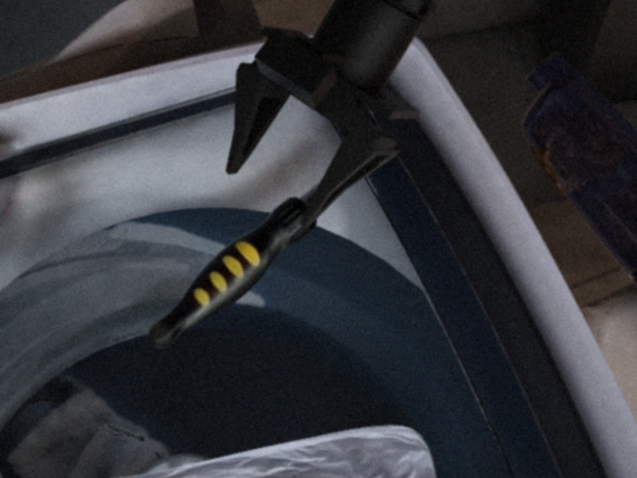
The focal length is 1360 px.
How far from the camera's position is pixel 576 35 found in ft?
5.531

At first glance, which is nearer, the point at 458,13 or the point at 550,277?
the point at 550,277

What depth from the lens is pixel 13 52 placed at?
1.063 metres

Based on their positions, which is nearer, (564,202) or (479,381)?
(479,381)

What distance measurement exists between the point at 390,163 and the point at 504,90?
837 mm

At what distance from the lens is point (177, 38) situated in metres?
1.113

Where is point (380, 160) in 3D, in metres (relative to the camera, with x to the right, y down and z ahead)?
(0.041, -0.052, 0.903)

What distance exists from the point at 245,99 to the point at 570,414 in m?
0.316

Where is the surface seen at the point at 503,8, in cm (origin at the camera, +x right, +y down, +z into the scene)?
(24.6, -30.8, 181.6)

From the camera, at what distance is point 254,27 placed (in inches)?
45.35

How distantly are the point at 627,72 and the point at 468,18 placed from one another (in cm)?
22.6

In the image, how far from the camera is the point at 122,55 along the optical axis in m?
1.075

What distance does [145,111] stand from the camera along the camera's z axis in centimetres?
101.0

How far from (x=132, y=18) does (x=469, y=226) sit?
0.323 m

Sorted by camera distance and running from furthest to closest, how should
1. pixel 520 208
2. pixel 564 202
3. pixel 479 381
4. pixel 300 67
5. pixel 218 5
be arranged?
pixel 564 202 → pixel 218 5 → pixel 520 208 → pixel 479 381 → pixel 300 67

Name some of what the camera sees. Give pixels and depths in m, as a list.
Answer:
- washing machine (567, 326): 0.981 m

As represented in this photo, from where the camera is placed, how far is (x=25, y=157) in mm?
987

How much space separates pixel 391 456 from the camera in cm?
89.8
